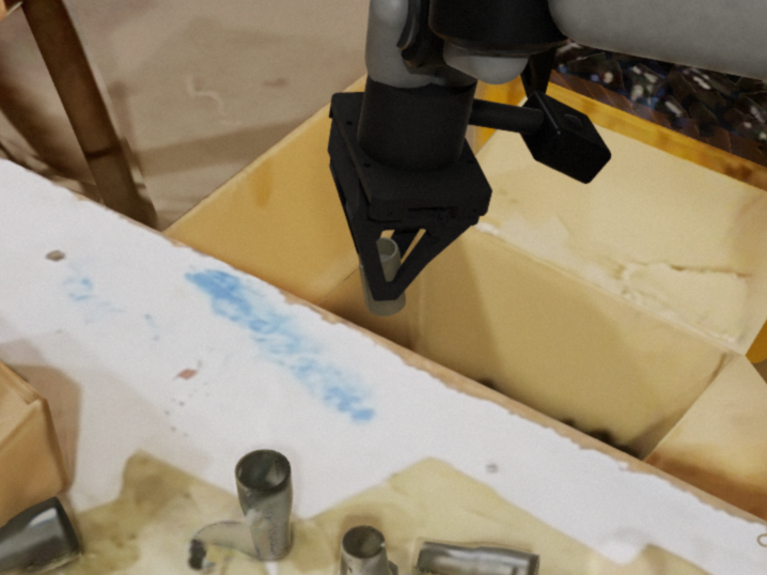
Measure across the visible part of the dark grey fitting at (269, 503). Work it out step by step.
True size ≈ 2.1 cm
Edges: (241, 507), (292, 500)
Size in the image = √((292 − 241)² + (507 − 500)²) = 51 px
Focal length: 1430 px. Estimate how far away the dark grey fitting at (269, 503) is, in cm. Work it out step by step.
Depth = focal length × true size / size in the image = 1430 × 2.1 / 51 = 58.9 cm
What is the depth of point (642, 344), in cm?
108.6
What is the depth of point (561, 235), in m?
1.127
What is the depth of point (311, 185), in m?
1.086
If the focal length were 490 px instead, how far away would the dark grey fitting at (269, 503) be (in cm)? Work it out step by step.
Depth = focal length × true size / size in the image = 490 × 2.1 / 51 = 20.2 cm
